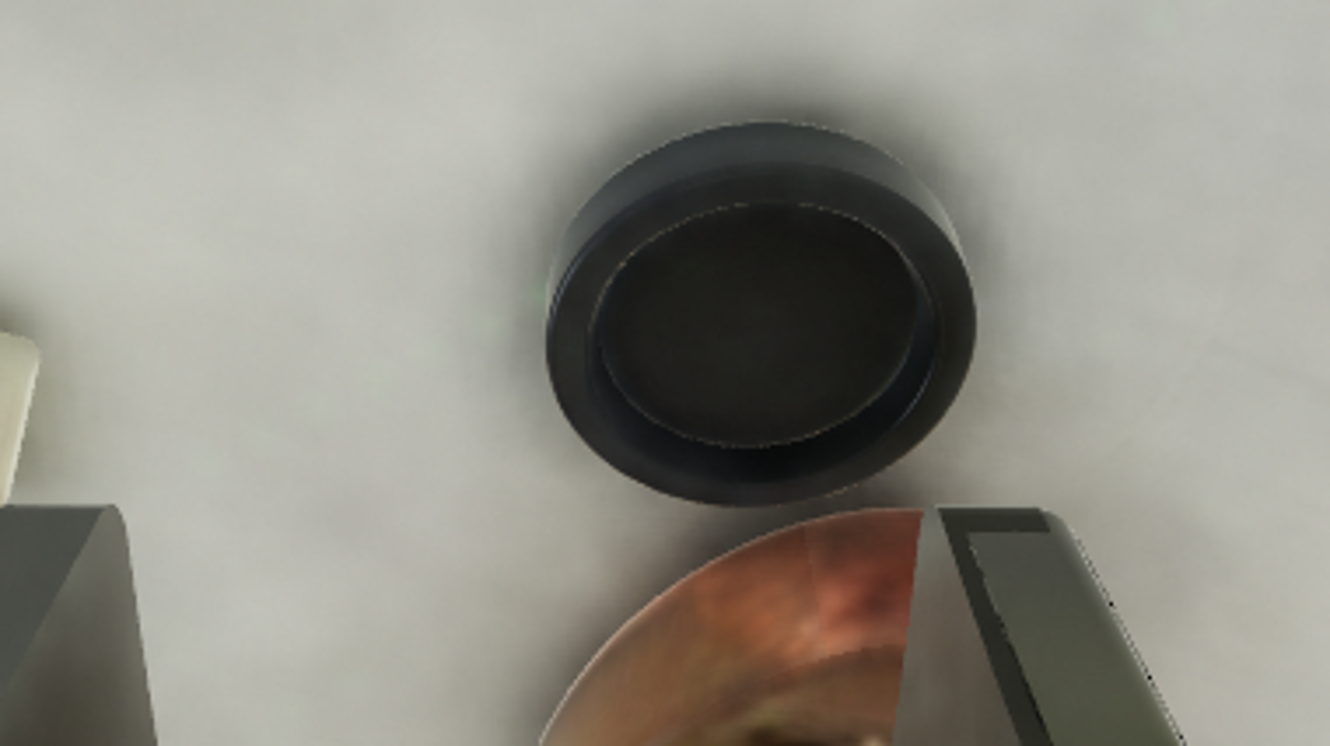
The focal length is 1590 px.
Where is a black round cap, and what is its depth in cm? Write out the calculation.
Pixel: (764, 260)
Endpoints: (546, 315), (975, 315)
Size in the image = 975 - 546 = 429 px
Real size ≈ 3.1 cm
Distance = focal length · real size / size in the image = 1590 · 3.1 / 429 = 11.5 cm
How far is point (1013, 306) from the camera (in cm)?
12.3
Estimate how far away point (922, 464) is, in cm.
13.3
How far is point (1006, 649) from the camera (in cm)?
7.2
